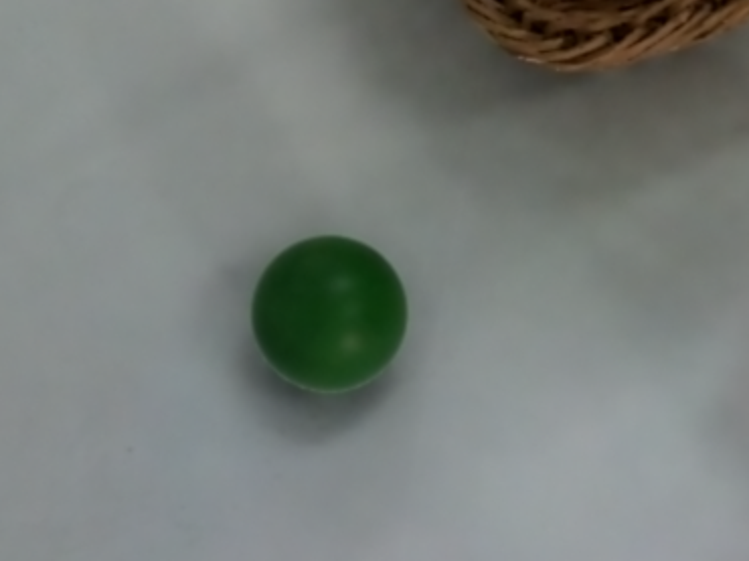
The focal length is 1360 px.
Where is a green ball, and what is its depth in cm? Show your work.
Location: (335, 341)
Endpoints: (273, 258), (384, 369)
Size in the image = √((384 - 273)² + (369 - 258)²) = 157 px
True size ≈ 4.3 cm
Depth = focal length × true size / size in the image = 1360 × 4.3 / 157 = 37.2 cm
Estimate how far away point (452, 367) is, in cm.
39.9
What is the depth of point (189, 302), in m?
0.407
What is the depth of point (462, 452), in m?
0.387
